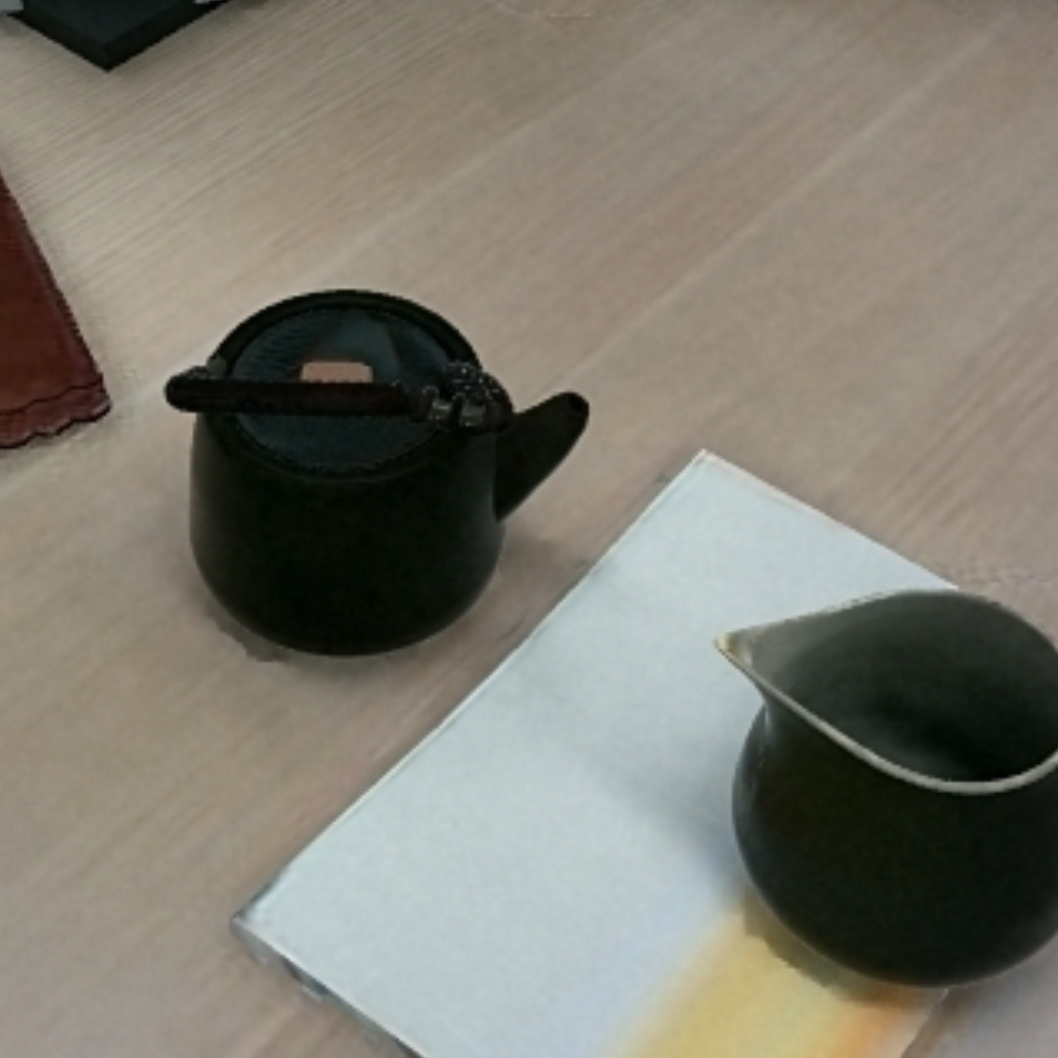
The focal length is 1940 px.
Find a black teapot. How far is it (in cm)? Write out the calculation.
Pixel: (407, 543)
Opposite edges: (246, 631), (430, 309)
Size in the image = √((430 - 246)² + (631 - 309)²) = 371 px
Real size ≈ 10.4 cm
Distance = focal length × real size / size in the image = 1940 × 10.4 / 371 = 54.4 cm
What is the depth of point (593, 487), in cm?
59.8
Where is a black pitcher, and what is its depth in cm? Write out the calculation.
Pixel: (846, 766)
Opposite edges: (941, 589), (1037, 954)
Size in the image = √((1037 - 941)² + (954 - 589)²) = 377 px
Real size ≈ 9.0 cm
Distance = focal length × real size / size in the image = 1940 × 9.0 / 377 = 46.3 cm
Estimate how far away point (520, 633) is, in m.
0.557
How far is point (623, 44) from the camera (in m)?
0.761
